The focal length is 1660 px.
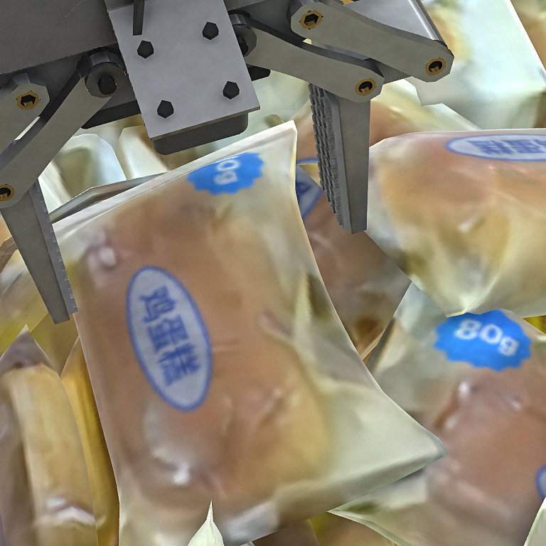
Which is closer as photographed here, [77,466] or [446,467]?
[446,467]

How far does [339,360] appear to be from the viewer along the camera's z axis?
1.582 ft

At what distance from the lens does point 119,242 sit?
1.730 ft

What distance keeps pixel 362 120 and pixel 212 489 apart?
0.11m

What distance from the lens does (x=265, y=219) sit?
522mm

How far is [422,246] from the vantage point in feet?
1.71

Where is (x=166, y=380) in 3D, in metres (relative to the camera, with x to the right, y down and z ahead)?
(-0.031, 0.032, 0.485)

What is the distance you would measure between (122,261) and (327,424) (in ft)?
0.30

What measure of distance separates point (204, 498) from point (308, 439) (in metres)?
0.03

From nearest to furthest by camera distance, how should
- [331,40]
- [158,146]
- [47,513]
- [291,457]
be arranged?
[158,146] → [331,40] → [291,457] → [47,513]

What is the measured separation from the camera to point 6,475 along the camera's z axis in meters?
0.55

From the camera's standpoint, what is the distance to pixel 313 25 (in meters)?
0.43

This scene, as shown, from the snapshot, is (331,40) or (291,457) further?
(291,457)

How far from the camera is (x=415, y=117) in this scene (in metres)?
0.60

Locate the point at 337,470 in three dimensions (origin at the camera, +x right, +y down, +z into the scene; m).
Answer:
(0.018, 0.057, 0.475)

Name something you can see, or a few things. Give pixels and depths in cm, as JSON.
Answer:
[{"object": "cake packet", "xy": [264, 375], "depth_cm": 47.7}]

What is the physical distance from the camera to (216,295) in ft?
1.64

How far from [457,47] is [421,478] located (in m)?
0.21
